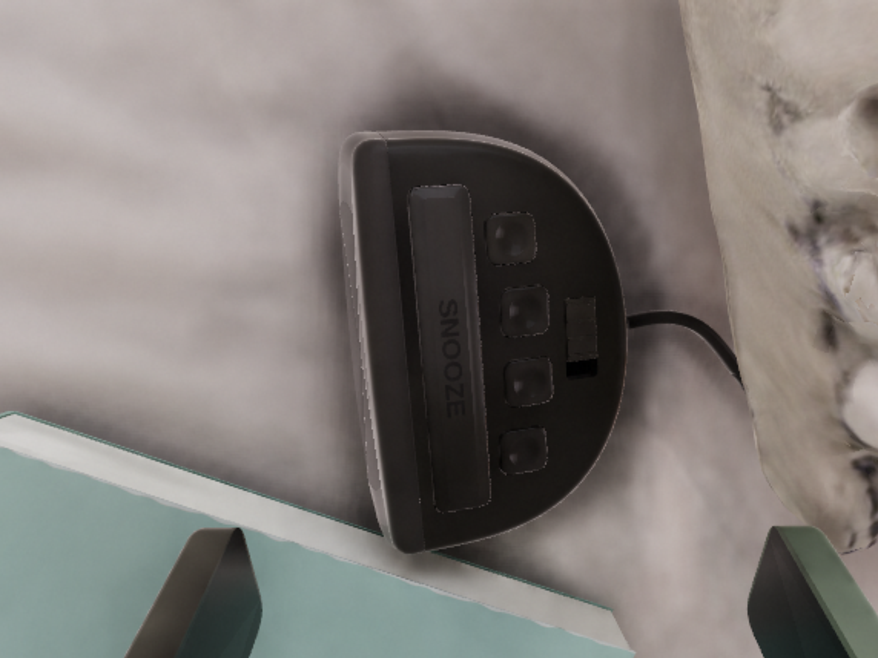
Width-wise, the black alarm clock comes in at 64 mm.
